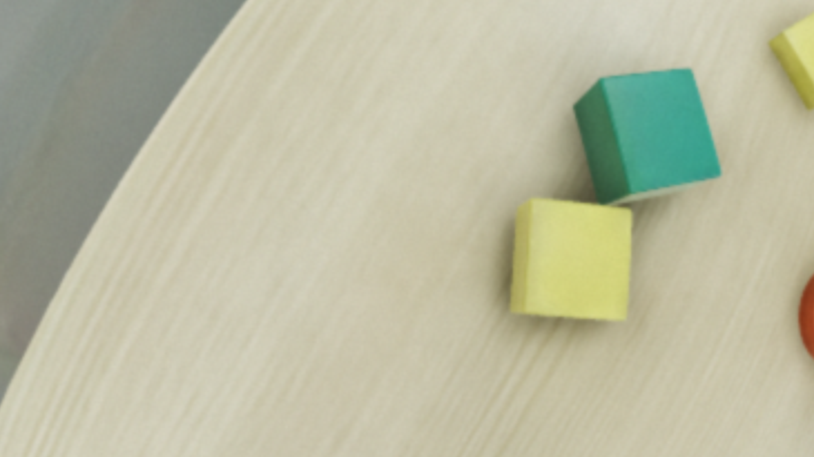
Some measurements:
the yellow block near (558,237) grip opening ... 3.3cm
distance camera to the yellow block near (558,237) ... 15.6cm
